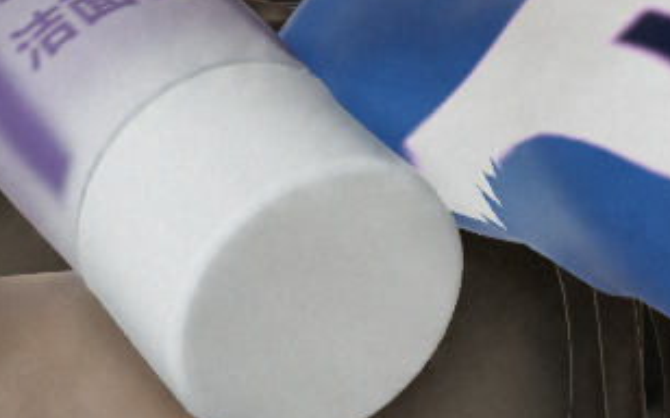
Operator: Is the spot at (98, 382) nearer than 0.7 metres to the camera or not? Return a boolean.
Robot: true
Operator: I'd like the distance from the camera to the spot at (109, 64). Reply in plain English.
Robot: 0.387 metres, roughly.
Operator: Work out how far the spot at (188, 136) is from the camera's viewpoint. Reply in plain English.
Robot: It's roughly 0.373 metres from the lens.
